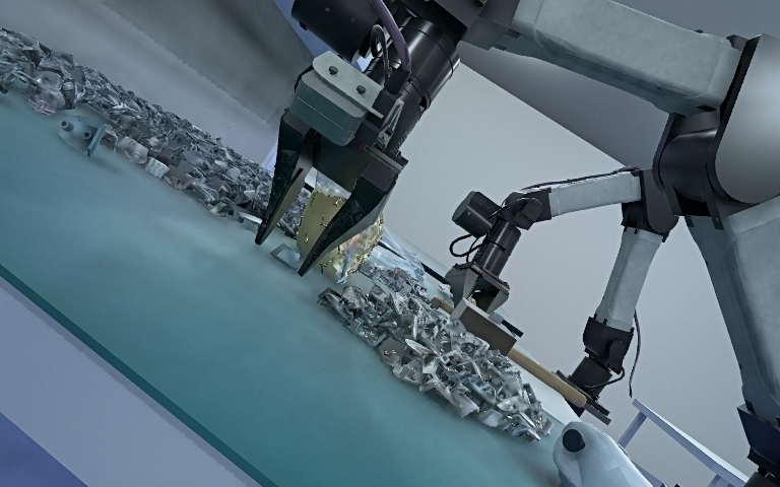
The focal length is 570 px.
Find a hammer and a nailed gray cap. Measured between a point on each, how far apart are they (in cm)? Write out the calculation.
Hammer: pixel (579, 397), depth: about 84.3 cm
Nailed gray cap: pixel (362, 334), depth: about 39.1 cm
Difference across the image: about 34.4 cm
Depth difference = 84.3 - 39.1 = 45.2 cm
Straight-line distance = sqrt(difference across the image^2 + depth difference^2) = sqrt(34.4^2 + 45.2^2) = 56.8 cm
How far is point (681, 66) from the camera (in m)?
0.441
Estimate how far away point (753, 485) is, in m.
0.511
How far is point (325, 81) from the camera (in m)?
0.333
